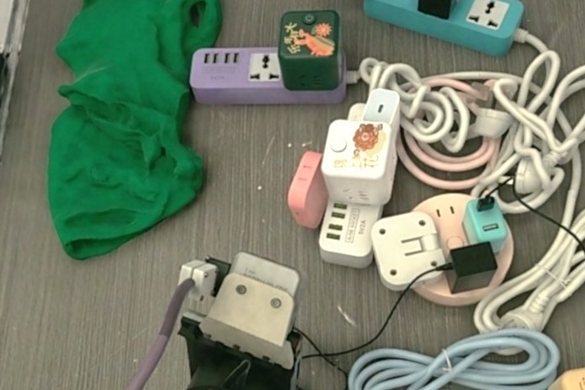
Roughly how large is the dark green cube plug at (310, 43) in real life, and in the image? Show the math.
Physical size ~ 7.6 cm
Edges: (310, 10), (310, 90)
Apparent size = 90 - 10 = 80 px
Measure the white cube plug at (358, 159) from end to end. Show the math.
Physical size ~ 7.5 cm
Edges: (355, 202), (362, 121)
Apparent size = sqrt((362 - 355)**2 + (202 - 121)**2) = 81 px
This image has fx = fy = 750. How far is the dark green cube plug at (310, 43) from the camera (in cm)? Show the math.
Distance from the camera = focal length * physical size / apparent size = 750 * 7.6 / 80 = 71.2 cm
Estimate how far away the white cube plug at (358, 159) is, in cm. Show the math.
Distance from the camera = focal length * physical size / apparent size = 750 * 7.5 / 81 = 69.4 cm
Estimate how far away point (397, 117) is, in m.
0.699
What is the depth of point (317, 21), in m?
0.709
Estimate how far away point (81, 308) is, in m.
0.738
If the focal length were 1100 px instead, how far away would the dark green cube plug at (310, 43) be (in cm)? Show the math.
Distance from the camera = focal length * physical size / apparent size = 1100 * 7.6 / 80 = 104.5 cm
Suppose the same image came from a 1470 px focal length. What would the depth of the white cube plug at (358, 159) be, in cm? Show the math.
Distance from the camera = focal length * physical size / apparent size = 1470 * 7.5 / 81 = 136.1 cm
